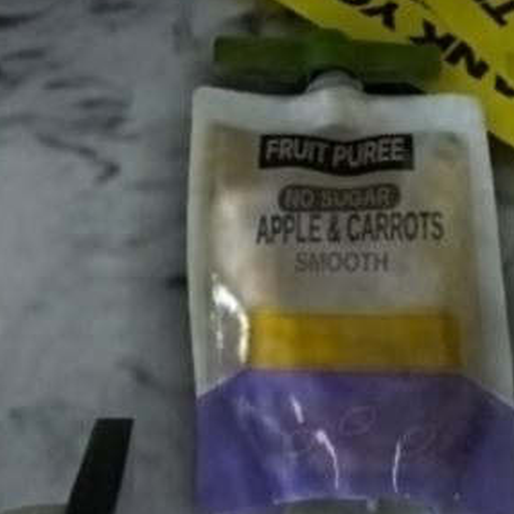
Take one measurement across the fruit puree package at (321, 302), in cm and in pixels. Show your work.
Actual size ≈ 7.4 cm
Endpoints: (188, 308), (504, 295)
Size in pixels = √((504 − 188)² + (308 − 295)²) = 316 px
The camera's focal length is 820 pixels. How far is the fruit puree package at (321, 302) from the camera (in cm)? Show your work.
Distance = focal length × actual size / size in pixels = 820 × 7.4 / 316 = 19.2 cm
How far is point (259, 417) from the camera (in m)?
0.170
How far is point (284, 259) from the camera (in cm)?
18.3
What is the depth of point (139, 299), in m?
0.206
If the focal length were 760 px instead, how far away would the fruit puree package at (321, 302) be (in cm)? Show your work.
Distance = focal length × actual size / size in pixels = 760 × 7.4 / 316 = 17.8 cm
